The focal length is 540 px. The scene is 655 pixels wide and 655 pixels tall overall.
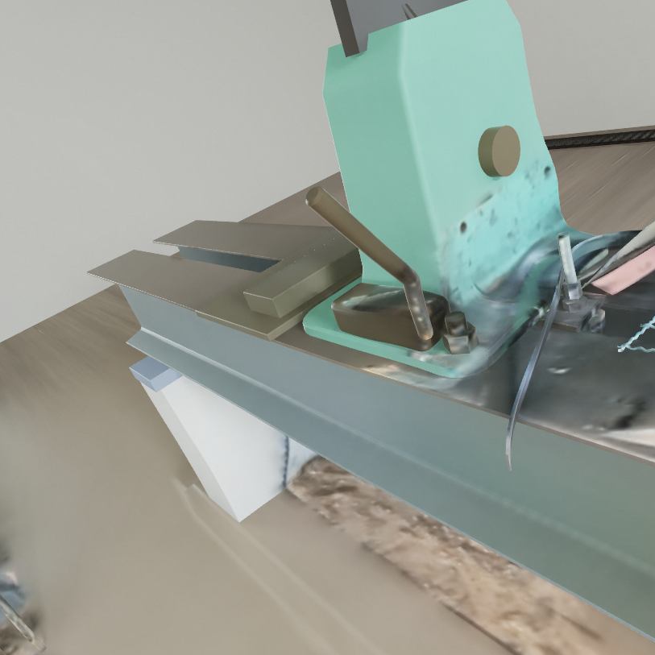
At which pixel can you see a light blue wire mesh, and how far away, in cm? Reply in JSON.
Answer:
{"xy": [647, 325], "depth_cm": 50.6}

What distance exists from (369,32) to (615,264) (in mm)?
407

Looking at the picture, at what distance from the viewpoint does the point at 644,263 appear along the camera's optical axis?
62.4 centimetres

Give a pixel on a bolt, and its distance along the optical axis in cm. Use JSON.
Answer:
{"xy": [571, 292], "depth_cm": 59.2}

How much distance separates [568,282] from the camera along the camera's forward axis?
0.59m

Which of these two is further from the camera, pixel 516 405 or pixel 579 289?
pixel 579 289

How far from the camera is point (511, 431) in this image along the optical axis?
0.47 m

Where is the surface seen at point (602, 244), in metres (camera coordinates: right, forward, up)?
(0.365, 0.693, 0.110)

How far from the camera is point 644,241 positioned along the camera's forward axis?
660 millimetres

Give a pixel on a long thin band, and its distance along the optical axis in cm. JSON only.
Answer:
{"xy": [549, 316], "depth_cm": 56.7}

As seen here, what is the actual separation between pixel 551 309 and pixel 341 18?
0.39 meters

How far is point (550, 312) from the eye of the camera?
569mm

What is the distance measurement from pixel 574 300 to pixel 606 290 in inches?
1.93

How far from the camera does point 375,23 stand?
596mm

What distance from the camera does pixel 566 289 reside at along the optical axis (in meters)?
0.59

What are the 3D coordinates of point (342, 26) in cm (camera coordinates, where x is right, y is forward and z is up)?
(1.6, 58.9, 32.9)

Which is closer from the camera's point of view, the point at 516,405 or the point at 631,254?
the point at 516,405

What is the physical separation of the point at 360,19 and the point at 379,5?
0.110ft

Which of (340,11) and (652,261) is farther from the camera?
(652,261)

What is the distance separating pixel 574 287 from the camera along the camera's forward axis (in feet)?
1.93
